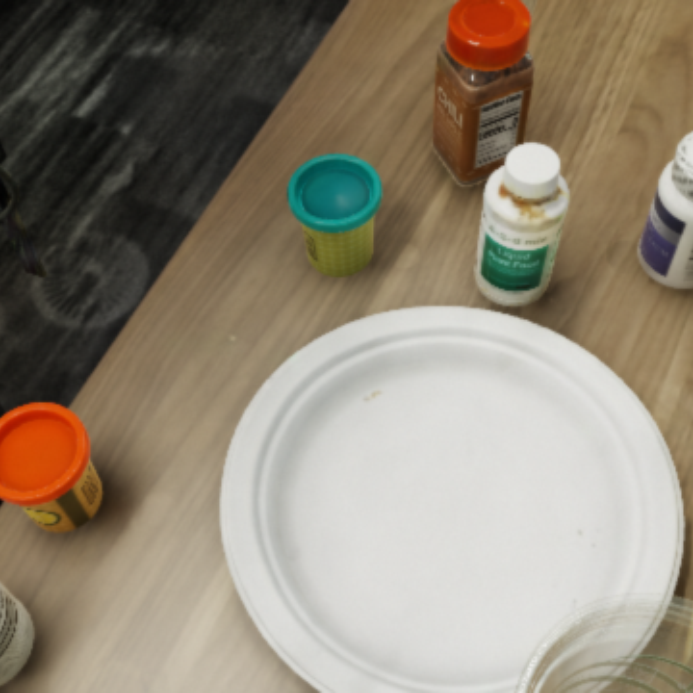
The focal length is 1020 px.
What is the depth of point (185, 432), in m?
0.540
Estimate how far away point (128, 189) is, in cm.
205.2
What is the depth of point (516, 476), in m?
0.512
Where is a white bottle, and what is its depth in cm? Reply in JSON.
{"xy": [505, 226], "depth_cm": 51.1}
